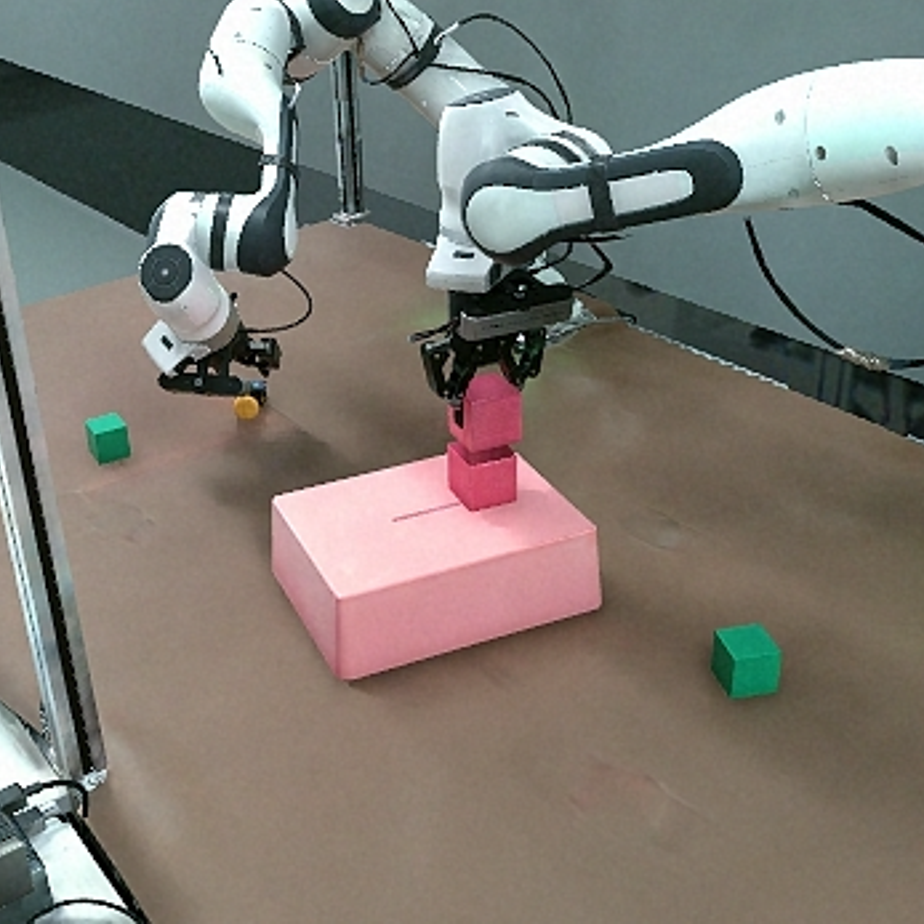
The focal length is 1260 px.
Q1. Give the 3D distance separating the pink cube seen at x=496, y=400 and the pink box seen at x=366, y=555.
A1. 0.7ft or so.

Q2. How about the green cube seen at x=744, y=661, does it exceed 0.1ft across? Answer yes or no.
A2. Yes.

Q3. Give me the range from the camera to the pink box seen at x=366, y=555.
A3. The camera is 4.5ft from the pink box seen at x=366, y=555.

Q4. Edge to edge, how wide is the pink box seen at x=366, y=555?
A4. My estimate is 1.1ft.

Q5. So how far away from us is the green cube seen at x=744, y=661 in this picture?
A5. About 4.1ft.

